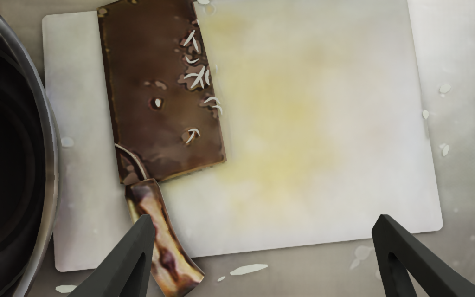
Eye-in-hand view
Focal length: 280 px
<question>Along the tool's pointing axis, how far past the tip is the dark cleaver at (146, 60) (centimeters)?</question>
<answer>22.0 cm.</answer>
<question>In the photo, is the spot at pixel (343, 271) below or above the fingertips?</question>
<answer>Below.</answer>
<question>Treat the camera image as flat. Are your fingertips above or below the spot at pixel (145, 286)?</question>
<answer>Above.</answer>
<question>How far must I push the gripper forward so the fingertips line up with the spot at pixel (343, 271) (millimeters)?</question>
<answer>66 mm.</answer>
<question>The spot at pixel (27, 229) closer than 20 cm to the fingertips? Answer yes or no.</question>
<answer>No.</answer>
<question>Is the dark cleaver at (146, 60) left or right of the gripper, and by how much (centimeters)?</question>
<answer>Left 11.0 cm.</answer>
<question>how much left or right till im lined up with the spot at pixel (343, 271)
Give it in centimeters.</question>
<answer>Right 10.2 cm.</answer>
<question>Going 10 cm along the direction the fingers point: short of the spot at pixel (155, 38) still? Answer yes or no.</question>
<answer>Yes.</answer>
